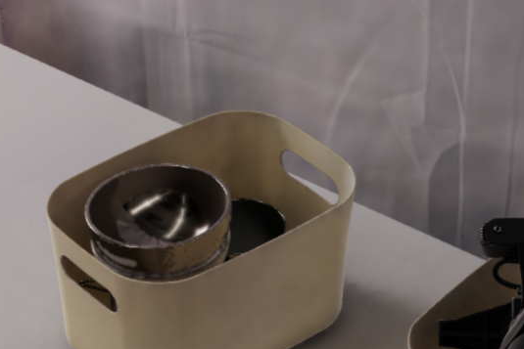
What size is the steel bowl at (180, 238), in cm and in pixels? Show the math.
Physical size ≈ 11.8 cm
Edge pixels: (87, 227), (232, 213)
Apparent size = √((232 - 87)² + (227 - 213)²) = 146 px
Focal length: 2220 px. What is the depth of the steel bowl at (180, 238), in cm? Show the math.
Depth = focal length × physical size / apparent size = 2220 × 11.8 / 146 = 179.4 cm
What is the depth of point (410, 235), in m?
2.051
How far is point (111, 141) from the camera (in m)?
2.164
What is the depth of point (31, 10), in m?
2.331
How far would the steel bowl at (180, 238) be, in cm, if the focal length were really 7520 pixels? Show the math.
Depth = focal length × physical size / apparent size = 7520 × 11.8 / 146 = 607.8 cm
